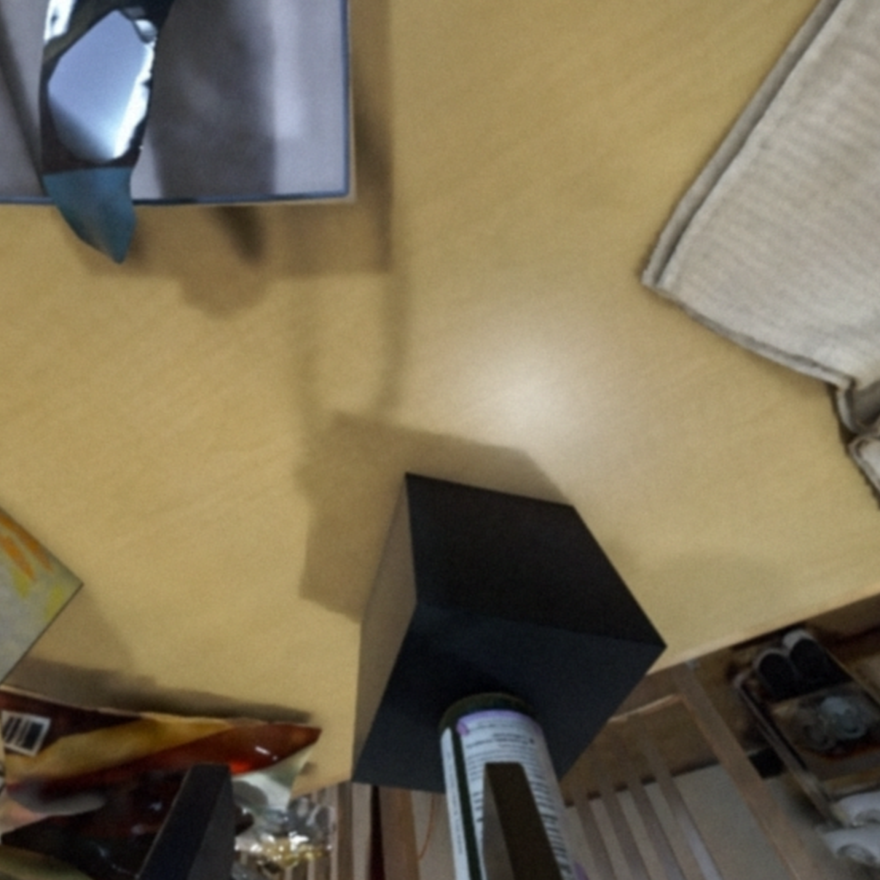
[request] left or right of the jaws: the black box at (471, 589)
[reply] Right
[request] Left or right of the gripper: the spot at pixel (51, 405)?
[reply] Left
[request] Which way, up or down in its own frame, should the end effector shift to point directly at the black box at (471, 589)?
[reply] Down
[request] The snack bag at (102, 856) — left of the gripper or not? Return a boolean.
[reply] True
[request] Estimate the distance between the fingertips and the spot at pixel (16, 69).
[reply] 29.8 cm
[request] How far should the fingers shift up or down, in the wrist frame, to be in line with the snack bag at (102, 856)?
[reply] Down: 28.1 cm
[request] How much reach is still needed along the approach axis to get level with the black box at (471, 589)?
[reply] 11.2 cm
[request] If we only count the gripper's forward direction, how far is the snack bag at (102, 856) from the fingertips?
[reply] 20.8 cm
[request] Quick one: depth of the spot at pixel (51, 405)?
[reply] 26.0 cm
